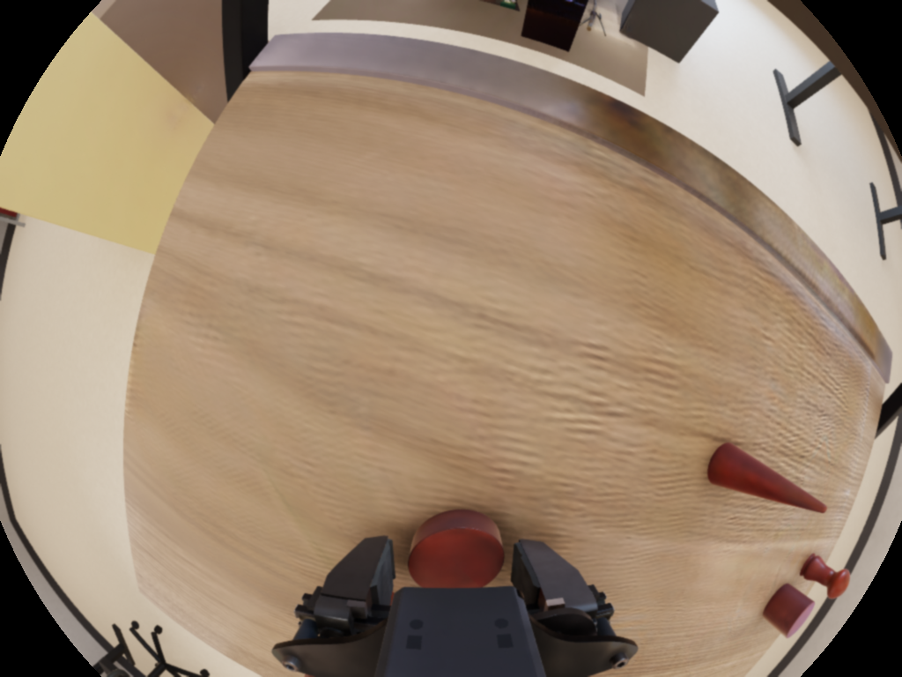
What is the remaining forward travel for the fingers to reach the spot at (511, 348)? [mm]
12mm
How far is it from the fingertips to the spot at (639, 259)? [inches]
6.1in
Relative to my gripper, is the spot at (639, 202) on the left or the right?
right
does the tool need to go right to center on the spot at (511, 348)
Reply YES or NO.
YES
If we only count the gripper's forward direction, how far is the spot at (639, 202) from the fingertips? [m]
0.010m
